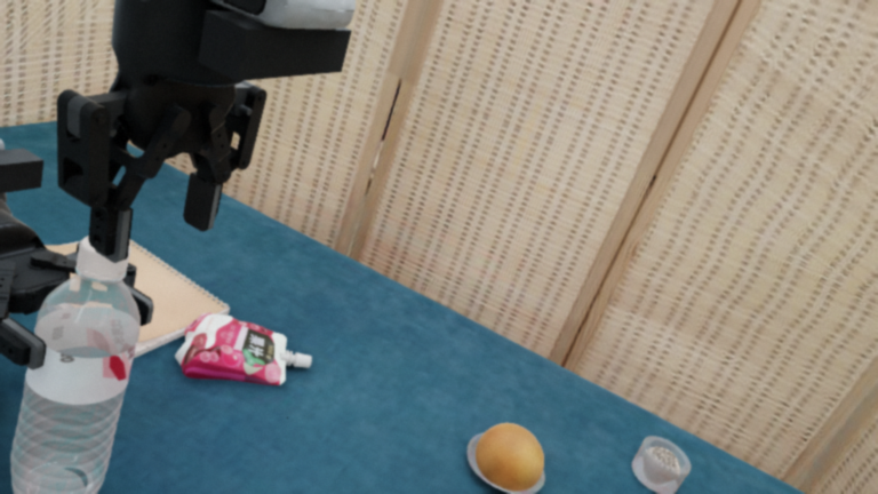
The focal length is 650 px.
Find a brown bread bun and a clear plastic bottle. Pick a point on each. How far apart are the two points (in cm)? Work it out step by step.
Brown bread bun: at (511, 459), depth ≈ 67.2 cm
Clear plastic bottle: at (81, 416), depth ≈ 47.1 cm
Offset in the image plane ≈ 34.8 cm
Depth offset = 67.2 - 47.1 = 20.1 cm
Total distance = √(offset in the image plane² + depth offset²) = √(34.8² + 20.1²) = 40.2 cm
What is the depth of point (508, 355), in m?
0.92
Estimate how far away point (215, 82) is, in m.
0.36
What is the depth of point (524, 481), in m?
0.67
